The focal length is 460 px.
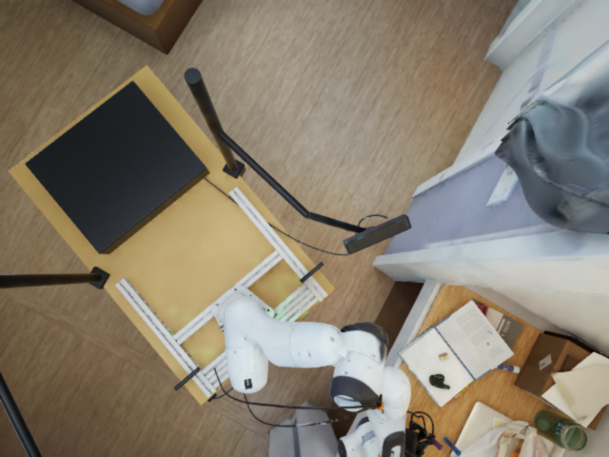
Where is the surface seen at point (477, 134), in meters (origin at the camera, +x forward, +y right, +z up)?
(2.312, 0.868, 0.471)

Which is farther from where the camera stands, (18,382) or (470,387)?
(18,382)

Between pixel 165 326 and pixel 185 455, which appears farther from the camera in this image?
pixel 185 455

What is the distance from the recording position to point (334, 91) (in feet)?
8.094

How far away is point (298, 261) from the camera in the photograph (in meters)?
1.618

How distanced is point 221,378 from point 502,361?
3.190 ft

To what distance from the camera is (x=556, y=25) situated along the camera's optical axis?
6.683ft

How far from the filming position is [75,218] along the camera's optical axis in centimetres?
153.9

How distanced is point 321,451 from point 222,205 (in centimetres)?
97.6

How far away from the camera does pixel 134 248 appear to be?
5.341ft

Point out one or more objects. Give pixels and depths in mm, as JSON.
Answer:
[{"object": "open book", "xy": [461, 340], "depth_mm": 1605}, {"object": "brown cardboard box", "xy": [536, 382], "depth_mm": 1531}, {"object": "green glass jar", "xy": [554, 419], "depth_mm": 1541}, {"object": "silver laptop", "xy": [492, 419], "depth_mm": 1615}, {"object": "paper", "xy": [581, 395], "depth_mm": 1462}, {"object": "papers", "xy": [554, 393], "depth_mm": 1463}]

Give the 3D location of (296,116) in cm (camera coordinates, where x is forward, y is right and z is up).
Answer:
(244.4, -4.3, 59.4)

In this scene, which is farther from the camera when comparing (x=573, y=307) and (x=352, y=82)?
(x=352, y=82)

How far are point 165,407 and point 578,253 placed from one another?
208.0 cm

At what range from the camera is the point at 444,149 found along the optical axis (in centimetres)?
247.2

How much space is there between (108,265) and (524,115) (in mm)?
1421

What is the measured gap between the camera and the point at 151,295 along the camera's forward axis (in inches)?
63.68

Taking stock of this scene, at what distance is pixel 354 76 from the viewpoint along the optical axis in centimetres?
248.1
